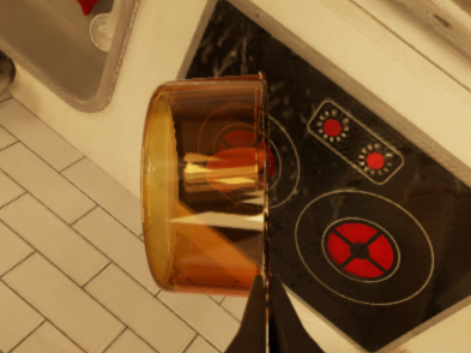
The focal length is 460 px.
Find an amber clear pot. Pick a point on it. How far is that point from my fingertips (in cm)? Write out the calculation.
Where the fingertips would meet: pixel (267, 290), depth ≈ 14.2 cm
Amber clear pot: pixel (183, 171), depth ≈ 13.5 cm
Forward = object depth − fingertip depth = 13.5 − 14.2 = -0.7 cm
Right of the fingertips ≈ -2.5 cm
Down from the fingertips ≈ -3.7 cm
Distance = √(forward² + right² + down²) = √((-0.7)² + (-2.5)² + (-3.7)²) = 4.5 cm
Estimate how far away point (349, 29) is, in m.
0.28
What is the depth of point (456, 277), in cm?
32.9
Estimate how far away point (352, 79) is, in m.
0.29
